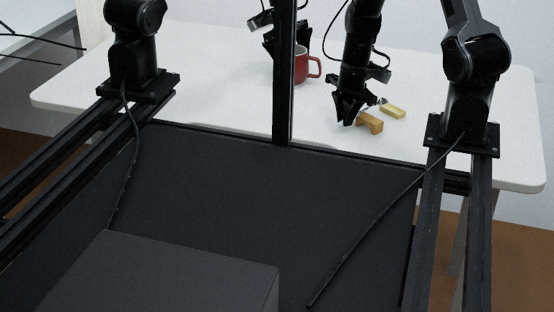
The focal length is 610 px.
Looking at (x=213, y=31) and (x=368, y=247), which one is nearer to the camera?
(x=368, y=247)

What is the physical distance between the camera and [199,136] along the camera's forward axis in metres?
1.09

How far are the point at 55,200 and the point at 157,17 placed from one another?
0.40m

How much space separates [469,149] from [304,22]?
26.74 inches

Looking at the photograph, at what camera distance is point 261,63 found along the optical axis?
65.84 inches

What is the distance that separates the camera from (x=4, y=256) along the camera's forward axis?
80.9 cm

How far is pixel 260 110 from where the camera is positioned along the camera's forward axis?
1.45 m

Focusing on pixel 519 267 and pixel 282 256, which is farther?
pixel 519 267

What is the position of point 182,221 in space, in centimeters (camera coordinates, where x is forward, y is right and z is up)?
(88.8, -13.7, -9.5)

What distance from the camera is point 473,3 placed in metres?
0.97

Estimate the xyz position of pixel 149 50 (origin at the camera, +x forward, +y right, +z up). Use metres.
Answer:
(1.134, -0.235, 0.195)

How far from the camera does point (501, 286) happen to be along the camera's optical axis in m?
2.01

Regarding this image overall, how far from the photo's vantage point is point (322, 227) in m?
0.88

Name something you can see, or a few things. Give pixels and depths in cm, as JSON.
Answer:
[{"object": "black wire", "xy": [111, 216], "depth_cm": 88.0}, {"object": "wooden block", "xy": [371, 122], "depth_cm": 135.0}]

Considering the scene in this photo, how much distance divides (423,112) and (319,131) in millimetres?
271

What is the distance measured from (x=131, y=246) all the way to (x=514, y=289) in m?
1.61

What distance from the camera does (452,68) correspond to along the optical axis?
975 mm

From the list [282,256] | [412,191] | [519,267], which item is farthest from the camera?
[519,267]
